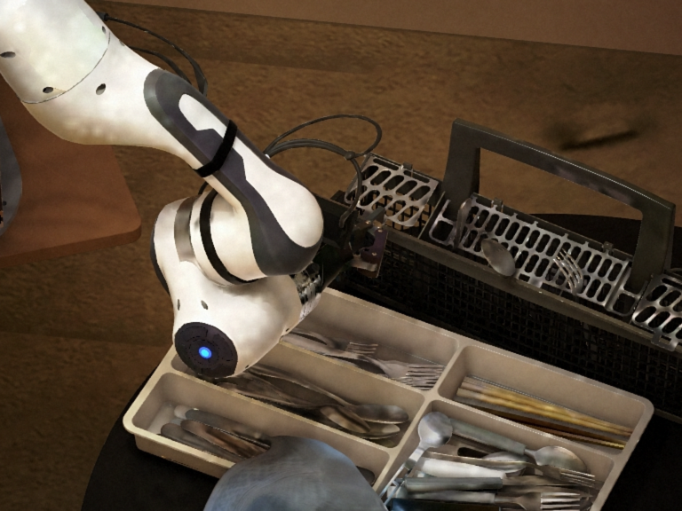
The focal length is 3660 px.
Give an estimate of the distance between the fork at pixel [529, 504] and the utensil at pixel [232, 442]. Answer in feet. Roughly is fine. Just the number.
Answer:
1
I'd like to know the distance between the grey dishwasher cutlery basket at pixel [646, 316] and the surface at [543, 123]. Answer in feet. Roughly is fine. Just the number.
Answer:
5
Give me the depth of the spoon at pixel [463, 428]. Answer in feet. Roughly is fine. Just the number.
Answer:
13
Estimate the camera's range to the grey dishwasher cutlery basket at pixel [646, 316]. Answer in feet. Roughly is fine. Just the number.
Answer:
13
